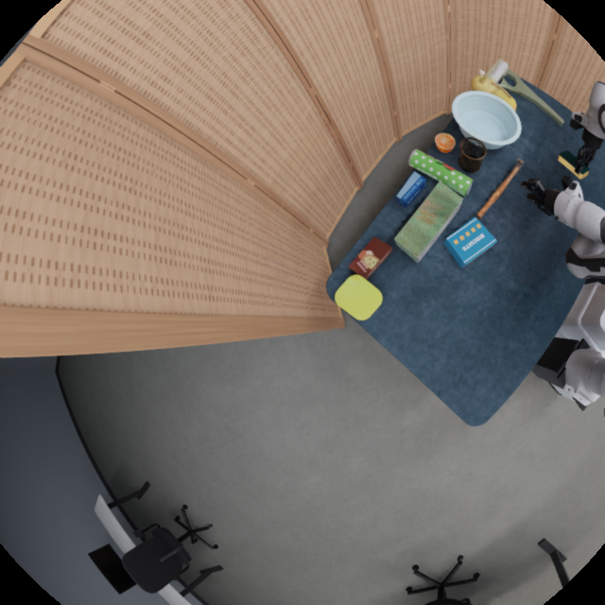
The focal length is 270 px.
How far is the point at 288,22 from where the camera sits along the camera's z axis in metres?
0.508

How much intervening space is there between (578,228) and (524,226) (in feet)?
0.943

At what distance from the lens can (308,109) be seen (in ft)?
2.833

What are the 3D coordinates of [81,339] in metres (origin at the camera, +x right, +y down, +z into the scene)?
(-0.311, 0.053, 0.282)

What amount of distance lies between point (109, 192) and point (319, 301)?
3.414ft

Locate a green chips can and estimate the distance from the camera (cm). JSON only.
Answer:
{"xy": [440, 171], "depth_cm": 72.0}

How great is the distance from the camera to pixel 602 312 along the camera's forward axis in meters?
0.501

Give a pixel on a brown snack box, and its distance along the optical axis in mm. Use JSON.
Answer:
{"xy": [376, 256], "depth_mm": 812}

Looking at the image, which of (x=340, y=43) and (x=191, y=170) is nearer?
(x=191, y=170)

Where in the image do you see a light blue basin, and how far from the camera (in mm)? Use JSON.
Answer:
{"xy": [468, 107], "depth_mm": 686}

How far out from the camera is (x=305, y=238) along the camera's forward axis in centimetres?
136.0

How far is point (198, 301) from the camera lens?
54.5 centimetres

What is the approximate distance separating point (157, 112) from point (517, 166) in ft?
3.594

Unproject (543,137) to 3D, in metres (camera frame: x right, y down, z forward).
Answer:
(0.951, -0.652, 0.594)

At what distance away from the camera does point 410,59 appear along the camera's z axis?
885 millimetres

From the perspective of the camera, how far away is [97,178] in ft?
1.116

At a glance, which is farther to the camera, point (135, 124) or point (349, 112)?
point (349, 112)

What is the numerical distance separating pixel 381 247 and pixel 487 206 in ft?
1.309

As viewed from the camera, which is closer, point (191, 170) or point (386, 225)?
point (191, 170)

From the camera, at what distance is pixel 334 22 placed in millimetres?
584

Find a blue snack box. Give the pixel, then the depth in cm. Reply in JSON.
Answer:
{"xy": [478, 240], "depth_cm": 68.1}
